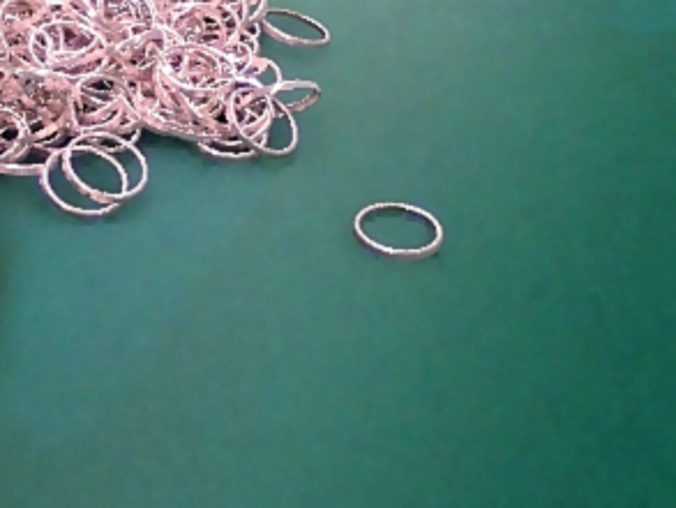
what's the real distance the point at x=47, y=79 to the point at x=554, y=345
About 205 mm
Let me check the distance from the point at x=441, y=469 to the point at x=522, y=190.
About 161 mm
How far does the camera sit from the point at x=141, y=114?
About 642 mm
